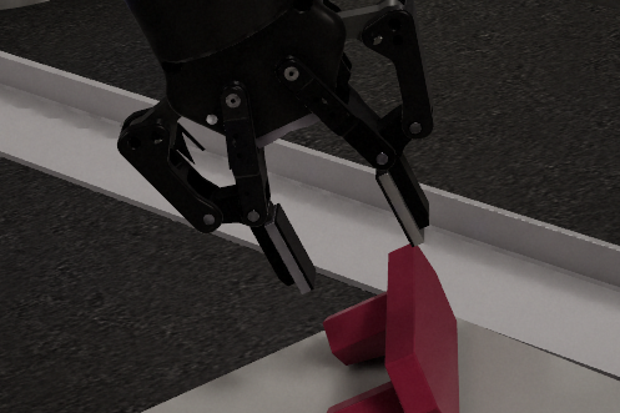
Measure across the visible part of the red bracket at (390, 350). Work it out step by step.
True size: about 6.1 cm
Edges: (332, 352), (457, 348)
Size in the image = sqrt((457 - 332)^2 + (352 - 348)^2) = 125 px
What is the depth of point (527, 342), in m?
1.366
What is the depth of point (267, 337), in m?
3.118
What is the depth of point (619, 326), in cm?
138.0
